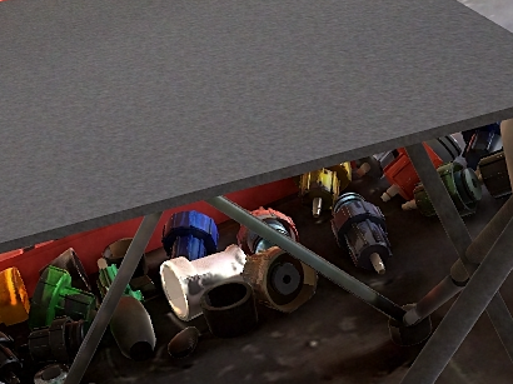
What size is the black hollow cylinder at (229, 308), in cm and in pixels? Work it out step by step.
Actual size ≈ 5.2 cm
Endpoints: (221, 282), (239, 336)
Size in pixels = sqrt((239 - 221)^2 + (336 - 282)^2) = 57 px
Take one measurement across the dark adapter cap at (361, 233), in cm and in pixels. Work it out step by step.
Actual size ≈ 4.8 cm
Endpoints: (335, 239), (386, 228)
Size in pixels = sqrt((386 - 335)^2 + (239 - 228)^2) = 52 px
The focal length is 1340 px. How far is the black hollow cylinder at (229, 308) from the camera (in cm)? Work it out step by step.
Depth = focal length * actual size / size in pixels = 1340 * 5.2 / 57 = 122.2 cm
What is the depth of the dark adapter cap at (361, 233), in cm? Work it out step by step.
Depth = focal length * actual size / size in pixels = 1340 * 4.8 / 52 = 123.7 cm
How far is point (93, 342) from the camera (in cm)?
104.8
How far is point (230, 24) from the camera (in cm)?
75.4
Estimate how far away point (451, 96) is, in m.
0.583
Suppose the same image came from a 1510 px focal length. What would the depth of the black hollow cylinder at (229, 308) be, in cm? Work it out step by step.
Depth = focal length * actual size / size in pixels = 1510 * 5.2 / 57 = 137.8 cm
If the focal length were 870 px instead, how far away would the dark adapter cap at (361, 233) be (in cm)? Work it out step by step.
Depth = focal length * actual size / size in pixels = 870 * 4.8 / 52 = 80.3 cm
